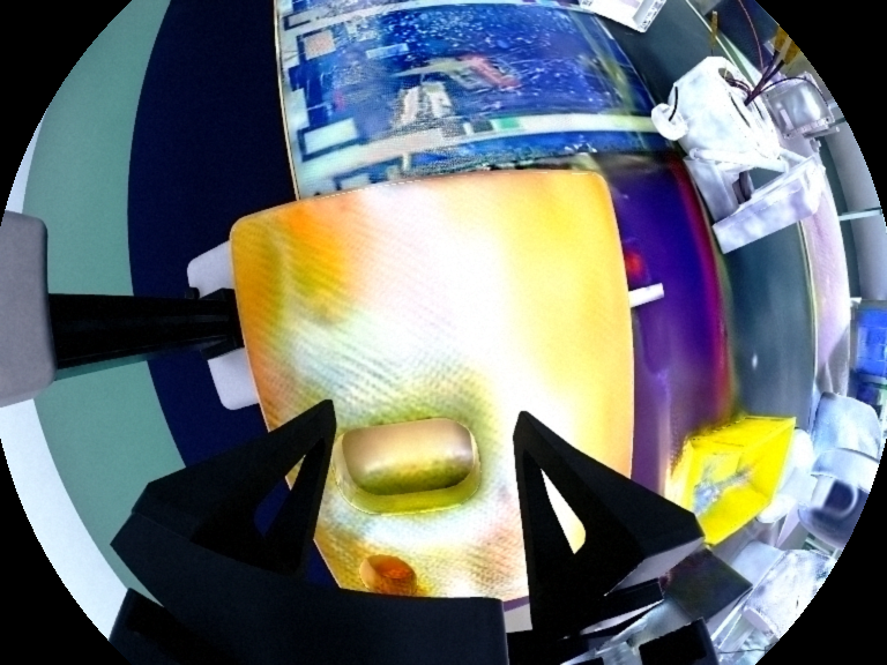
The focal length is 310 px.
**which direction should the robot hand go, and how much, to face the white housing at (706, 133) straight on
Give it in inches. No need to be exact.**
right 10 inches, up 7 inches

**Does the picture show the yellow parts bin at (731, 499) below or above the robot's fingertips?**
below

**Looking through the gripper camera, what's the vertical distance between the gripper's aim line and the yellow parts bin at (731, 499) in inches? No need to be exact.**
down 8 inches

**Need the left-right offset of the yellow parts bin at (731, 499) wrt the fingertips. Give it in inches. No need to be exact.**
right 14 inches

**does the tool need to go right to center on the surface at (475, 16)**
yes

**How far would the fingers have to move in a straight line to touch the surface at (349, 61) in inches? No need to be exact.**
~12 inches

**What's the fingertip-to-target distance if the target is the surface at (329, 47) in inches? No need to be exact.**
~13 inches

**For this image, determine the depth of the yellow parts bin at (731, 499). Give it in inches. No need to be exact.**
~9 inches

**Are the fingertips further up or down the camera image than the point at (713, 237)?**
down

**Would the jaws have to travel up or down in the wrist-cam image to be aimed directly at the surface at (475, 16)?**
up

